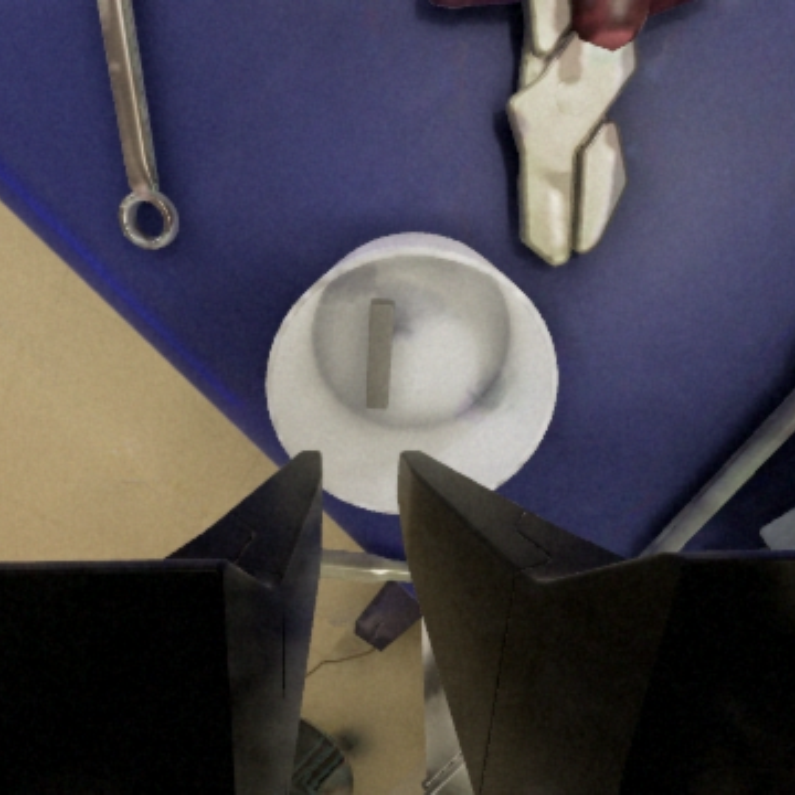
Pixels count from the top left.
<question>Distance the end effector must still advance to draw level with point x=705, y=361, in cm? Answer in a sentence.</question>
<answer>To be level with point x=705, y=361, the gripper must still advance 5.3 cm.</answer>
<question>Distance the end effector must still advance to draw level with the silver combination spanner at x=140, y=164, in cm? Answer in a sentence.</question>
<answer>To be level with the silver combination spanner at x=140, y=164, the gripper must still advance 6.9 cm.</answer>
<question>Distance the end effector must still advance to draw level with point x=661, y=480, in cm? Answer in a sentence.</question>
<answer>To be level with point x=661, y=480, the gripper must still advance 5.6 cm.</answer>
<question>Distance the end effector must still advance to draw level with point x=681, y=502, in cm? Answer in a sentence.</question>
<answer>To be level with point x=681, y=502, the gripper must still advance 5.6 cm.</answer>
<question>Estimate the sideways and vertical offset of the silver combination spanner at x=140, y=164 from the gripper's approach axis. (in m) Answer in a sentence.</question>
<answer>To line the gripper up with the silver combination spanner at x=140, y=164 in its own frame, it should move 0.055 m left and 0.061 m up.</answer>
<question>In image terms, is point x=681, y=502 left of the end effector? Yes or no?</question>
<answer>no</answer>
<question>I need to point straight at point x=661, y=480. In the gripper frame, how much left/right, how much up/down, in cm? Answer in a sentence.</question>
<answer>The alignment correction needed for point x=661, y=480 in the end effector's frame is 10.4 cm right and 3.6 cm down.</answer>
